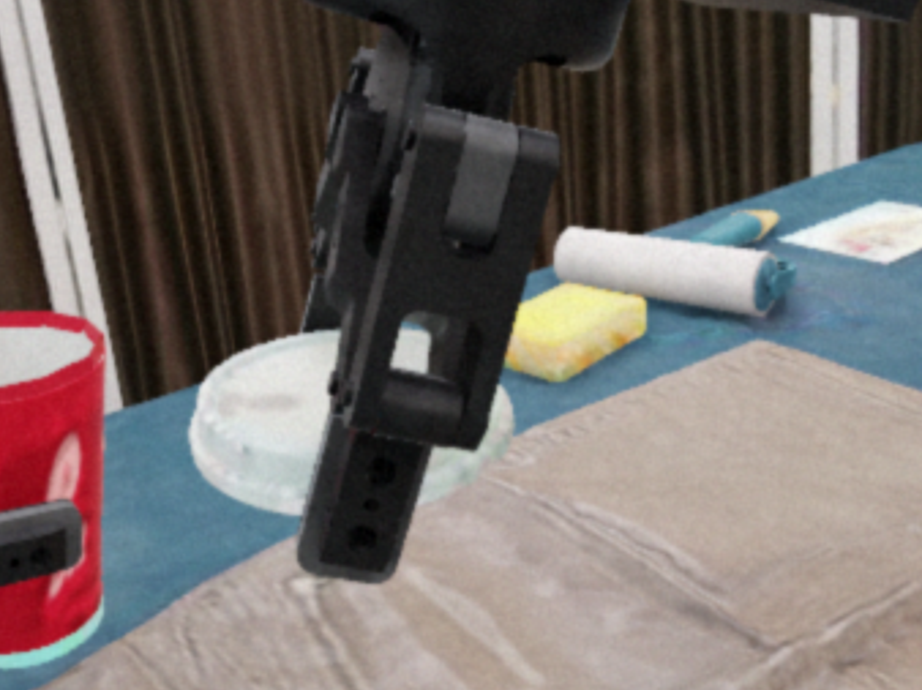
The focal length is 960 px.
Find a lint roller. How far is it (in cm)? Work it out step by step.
Location: (680, 274)
Opposite edges: (553, 263), (793, 263)
Span in the image = 793 - 553 = 240 px
True span ~ 17.2 cm
Distance from the camera = focal length * true span / span in the image = 960 * 17.2 / 240 = 68.8 cm
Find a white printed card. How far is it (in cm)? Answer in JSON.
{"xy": [893, 225], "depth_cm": 81.9}
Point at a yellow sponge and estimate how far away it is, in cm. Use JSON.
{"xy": [549, 342], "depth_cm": 61.5}
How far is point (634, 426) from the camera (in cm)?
54.5
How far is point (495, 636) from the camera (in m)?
0.400
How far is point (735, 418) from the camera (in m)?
0.542
